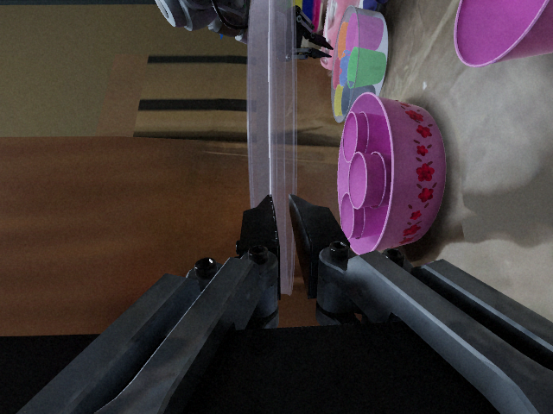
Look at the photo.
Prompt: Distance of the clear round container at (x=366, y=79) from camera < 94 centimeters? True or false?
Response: True.

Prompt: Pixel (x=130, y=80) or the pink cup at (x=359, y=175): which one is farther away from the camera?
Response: Pixel (x=130, y=80).

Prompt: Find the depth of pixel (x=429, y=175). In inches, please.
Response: 12.2 inches.

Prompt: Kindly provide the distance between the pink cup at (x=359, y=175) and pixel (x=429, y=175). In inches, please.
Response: 4.0 inches.

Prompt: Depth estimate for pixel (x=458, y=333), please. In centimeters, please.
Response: 3.9 centimeters.

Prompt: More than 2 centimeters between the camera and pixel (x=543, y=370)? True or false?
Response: True.

